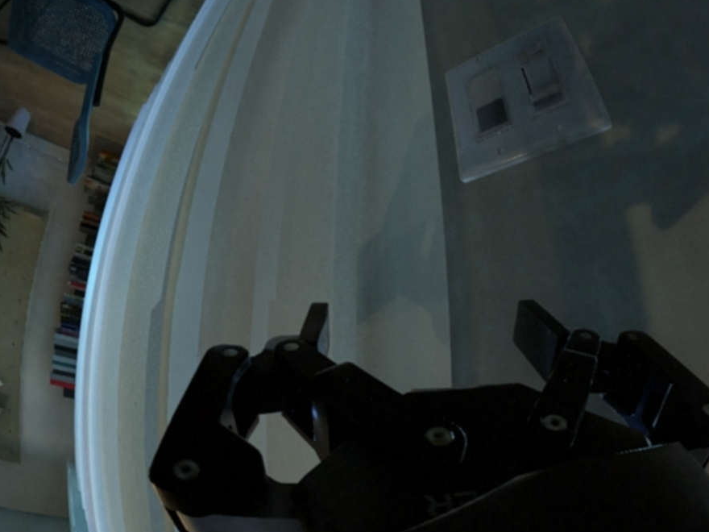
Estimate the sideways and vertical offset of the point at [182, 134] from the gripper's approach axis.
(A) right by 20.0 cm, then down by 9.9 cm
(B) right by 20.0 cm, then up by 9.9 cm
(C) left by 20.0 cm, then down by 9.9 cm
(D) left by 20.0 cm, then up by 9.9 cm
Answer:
D
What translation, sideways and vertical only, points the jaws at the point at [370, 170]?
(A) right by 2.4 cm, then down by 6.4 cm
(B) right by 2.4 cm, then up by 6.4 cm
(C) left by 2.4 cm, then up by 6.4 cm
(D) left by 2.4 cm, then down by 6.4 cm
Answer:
C
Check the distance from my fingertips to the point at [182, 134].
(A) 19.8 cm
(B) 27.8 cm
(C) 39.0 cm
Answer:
B
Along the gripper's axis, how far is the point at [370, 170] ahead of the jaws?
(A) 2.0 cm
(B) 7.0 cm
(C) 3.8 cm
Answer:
A
